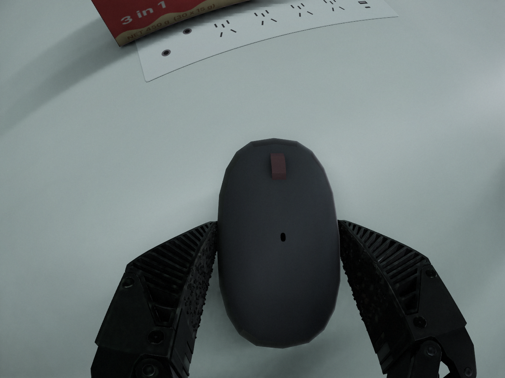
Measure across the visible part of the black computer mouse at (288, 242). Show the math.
Real size ~ 5.6 cm
Edge pixels: (217, 245), (339, 240)
Size in the image = sqrt((339 - 217)**2 + (245 - 240)**2) = 122 px
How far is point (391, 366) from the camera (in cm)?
6.6
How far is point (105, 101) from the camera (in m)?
0.195
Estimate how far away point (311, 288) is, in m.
0.099
